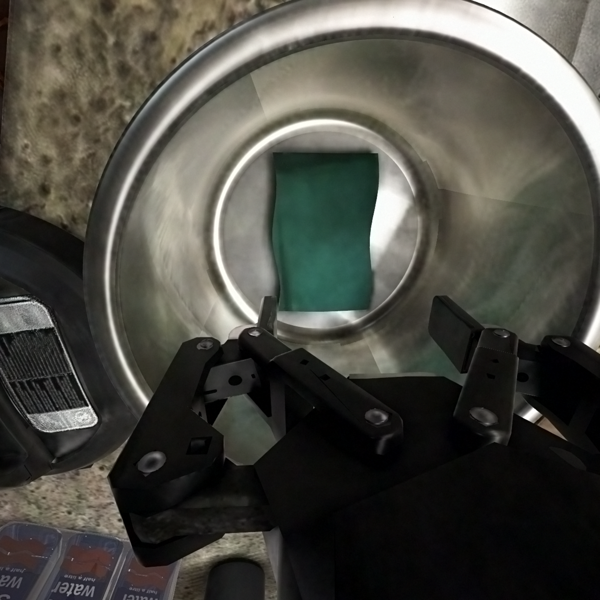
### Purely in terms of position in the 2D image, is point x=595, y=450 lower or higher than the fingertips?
Lower

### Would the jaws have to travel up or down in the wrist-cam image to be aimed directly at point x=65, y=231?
Up

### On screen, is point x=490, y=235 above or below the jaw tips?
Above

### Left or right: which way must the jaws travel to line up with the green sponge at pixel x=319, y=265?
Left

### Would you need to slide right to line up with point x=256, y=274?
No

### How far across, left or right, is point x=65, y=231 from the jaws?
Left 18.9 centimeters

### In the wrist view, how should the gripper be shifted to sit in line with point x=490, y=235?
Right 8.1 centimeters, up 3.4 centimeters

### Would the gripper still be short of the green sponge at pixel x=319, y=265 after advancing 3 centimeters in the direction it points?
Yes

